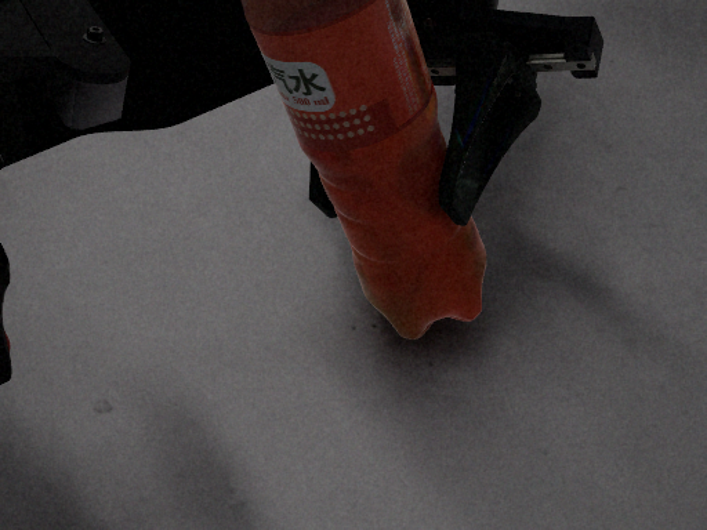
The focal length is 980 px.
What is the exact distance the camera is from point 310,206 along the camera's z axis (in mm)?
546

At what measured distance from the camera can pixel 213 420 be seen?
1.498 feet

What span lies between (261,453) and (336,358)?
62mm

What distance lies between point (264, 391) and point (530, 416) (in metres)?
0.126

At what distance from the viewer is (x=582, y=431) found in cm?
44.8

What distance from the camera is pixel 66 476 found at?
1.441 ft

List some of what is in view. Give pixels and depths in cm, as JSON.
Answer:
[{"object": "orange soda bottle", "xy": [365, 163], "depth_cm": 39.8}]

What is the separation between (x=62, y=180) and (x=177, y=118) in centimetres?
57.9

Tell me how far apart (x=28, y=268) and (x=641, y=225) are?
0.330 metres

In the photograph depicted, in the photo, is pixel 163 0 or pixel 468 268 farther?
pixel 163 0

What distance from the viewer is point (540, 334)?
0.484 m

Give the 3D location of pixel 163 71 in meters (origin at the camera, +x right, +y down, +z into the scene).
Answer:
(-0.211, -0.215, 1.087)

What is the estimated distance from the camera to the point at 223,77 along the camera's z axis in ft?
3.726

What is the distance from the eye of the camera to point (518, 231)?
53.0cm

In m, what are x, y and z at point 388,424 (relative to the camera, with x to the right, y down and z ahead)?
(0.016, 0.074, 0.453)

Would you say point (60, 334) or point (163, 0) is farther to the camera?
point (163, 0)

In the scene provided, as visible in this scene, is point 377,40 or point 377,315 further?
point 377,315

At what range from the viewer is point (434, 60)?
0.457m
